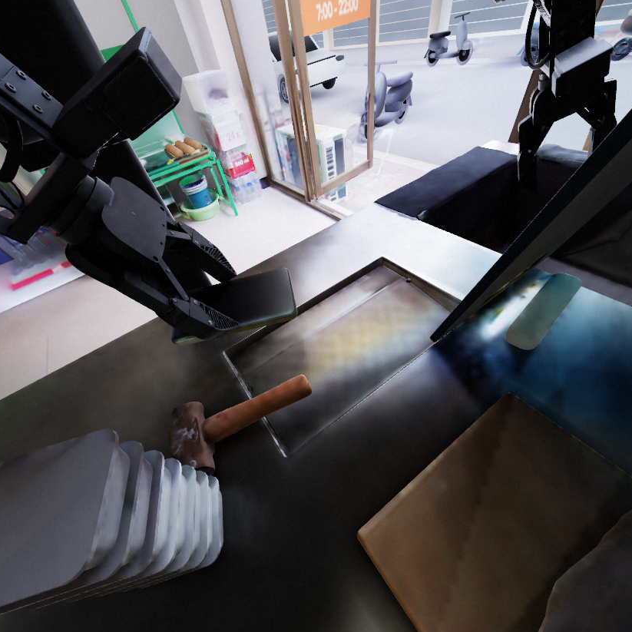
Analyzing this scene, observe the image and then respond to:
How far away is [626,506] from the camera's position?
0.585ft

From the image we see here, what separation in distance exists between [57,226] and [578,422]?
0.465 meters

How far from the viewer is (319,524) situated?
207 millimetres

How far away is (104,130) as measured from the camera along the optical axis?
0.169m

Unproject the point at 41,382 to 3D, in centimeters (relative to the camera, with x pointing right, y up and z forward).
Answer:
(-40.7, -10.3, 36.7)

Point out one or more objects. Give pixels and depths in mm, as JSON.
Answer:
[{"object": "hammer", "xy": [194, 435], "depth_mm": 244}, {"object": "grey-green rounded bar", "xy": [541, 308], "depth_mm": 310}]

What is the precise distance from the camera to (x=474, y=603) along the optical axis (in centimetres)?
15.2

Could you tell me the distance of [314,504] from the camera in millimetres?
217

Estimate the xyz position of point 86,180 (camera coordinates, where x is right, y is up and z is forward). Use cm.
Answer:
(-16.9, 9.6, 20.0)

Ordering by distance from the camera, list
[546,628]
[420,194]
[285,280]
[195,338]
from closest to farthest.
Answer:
[546,628] → [195,338] → [285,280] → [420,194]

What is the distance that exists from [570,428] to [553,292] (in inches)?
6.45

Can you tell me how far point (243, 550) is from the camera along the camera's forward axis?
0.200 meters

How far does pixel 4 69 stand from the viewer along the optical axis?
0.160 m

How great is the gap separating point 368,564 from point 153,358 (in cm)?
35.9

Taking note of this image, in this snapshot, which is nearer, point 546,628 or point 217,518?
point 546,628

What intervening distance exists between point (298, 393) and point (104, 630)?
0.239m

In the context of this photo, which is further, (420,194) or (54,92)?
(420,194)

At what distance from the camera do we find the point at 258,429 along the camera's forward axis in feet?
0.895
